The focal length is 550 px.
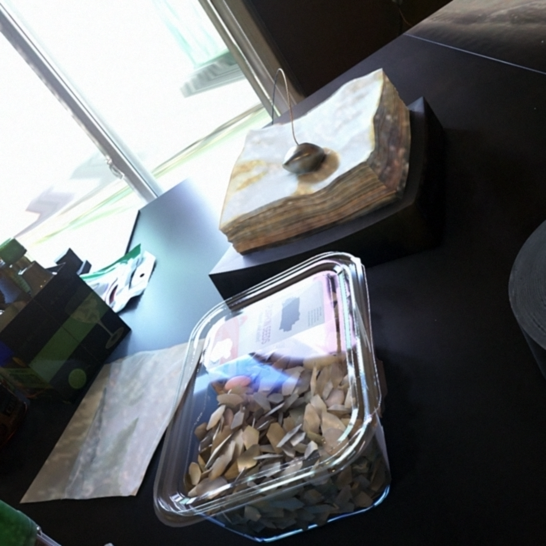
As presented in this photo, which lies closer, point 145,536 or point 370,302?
point 145,536

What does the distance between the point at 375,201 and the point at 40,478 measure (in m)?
0.401

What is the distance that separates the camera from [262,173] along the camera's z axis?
1.791 feet

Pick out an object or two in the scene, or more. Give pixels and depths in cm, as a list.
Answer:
- white paper napkin [129, 402]: 52.9 cm
- clear plastic container [361, 460]: 27.2 cm

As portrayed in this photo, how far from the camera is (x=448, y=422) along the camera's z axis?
1.042 feet

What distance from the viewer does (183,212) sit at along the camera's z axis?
2.934ft

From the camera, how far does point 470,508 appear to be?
10.75 inches

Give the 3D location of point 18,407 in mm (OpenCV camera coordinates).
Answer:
(-297, 157, 639)

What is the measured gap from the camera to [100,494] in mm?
445

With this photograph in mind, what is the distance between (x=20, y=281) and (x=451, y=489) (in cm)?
51.6

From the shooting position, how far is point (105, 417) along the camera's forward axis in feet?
1.742

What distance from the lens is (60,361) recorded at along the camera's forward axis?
0.592 metres

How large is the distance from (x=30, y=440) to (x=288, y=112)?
68.6 centimetres

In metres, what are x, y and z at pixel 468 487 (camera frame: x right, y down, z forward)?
(0.101, 0.111, 0.282)

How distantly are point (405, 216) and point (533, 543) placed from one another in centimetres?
25.6

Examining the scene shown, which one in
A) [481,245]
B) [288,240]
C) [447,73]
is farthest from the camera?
[447,73]

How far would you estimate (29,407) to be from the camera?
65.5cm

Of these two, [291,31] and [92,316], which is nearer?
[92,316]
